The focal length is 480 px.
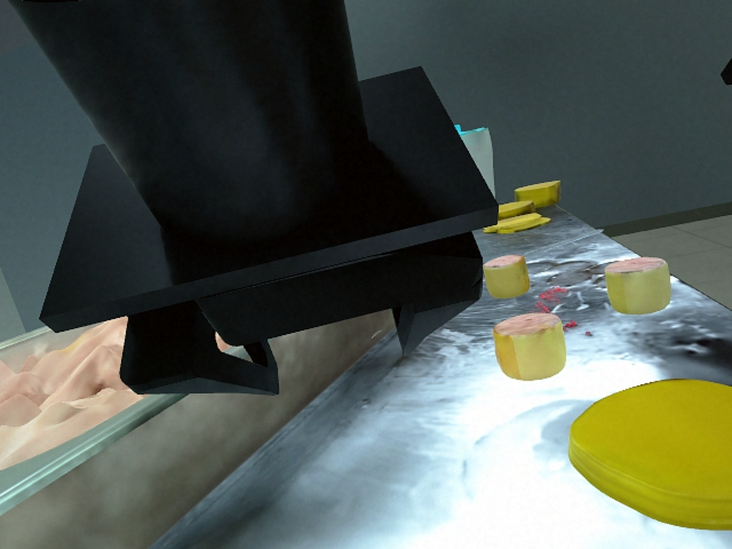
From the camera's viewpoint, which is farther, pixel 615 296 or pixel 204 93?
pixel 615 296

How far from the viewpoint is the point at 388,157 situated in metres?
0.121

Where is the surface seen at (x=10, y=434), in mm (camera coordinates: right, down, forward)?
(-150, 68, 205)

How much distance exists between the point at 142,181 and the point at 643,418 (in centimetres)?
21.1

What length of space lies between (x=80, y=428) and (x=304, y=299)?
0.144 meters

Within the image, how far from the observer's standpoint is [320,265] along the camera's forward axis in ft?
0.355

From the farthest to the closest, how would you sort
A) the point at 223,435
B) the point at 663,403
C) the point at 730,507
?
the point at 223,435 > the point at 663,403 > the point at 730,507

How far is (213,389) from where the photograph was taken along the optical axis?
5.89 inches

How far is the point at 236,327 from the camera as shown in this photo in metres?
0.119

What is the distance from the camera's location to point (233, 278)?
10.6cm

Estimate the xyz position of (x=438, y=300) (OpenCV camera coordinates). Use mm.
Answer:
(19, 7, 126)

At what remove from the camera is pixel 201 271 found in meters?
0.106

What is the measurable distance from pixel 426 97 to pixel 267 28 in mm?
68

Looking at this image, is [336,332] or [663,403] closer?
[663,403]

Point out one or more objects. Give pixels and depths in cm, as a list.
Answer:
- dumpling (512,268): 42.3 cm

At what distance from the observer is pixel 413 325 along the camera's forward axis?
0.143 meters

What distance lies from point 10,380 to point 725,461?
1.346 feet

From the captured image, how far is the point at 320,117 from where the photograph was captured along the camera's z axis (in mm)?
93
